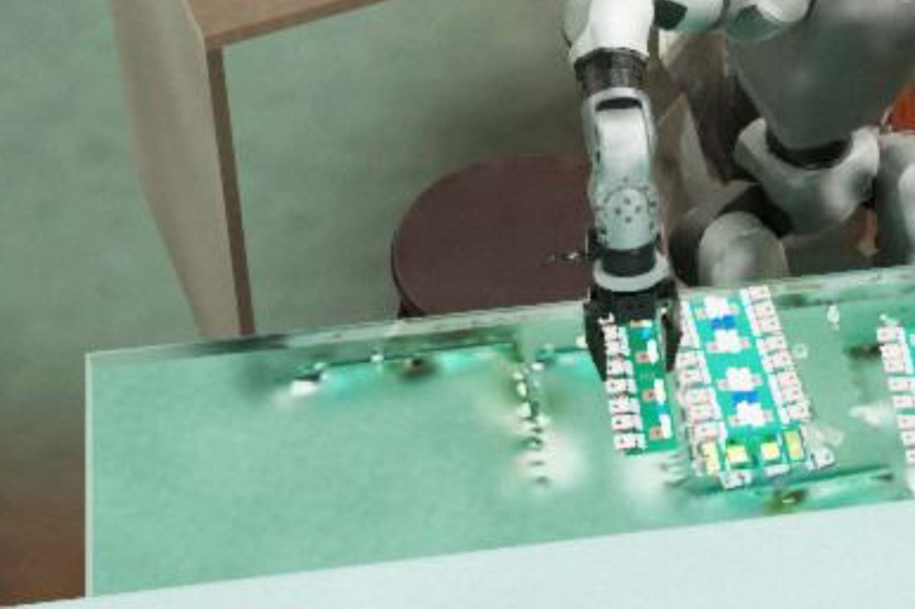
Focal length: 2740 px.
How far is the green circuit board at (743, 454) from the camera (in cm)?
245.2
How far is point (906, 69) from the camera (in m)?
2.74
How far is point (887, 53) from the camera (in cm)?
265.7
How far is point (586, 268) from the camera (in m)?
3.17
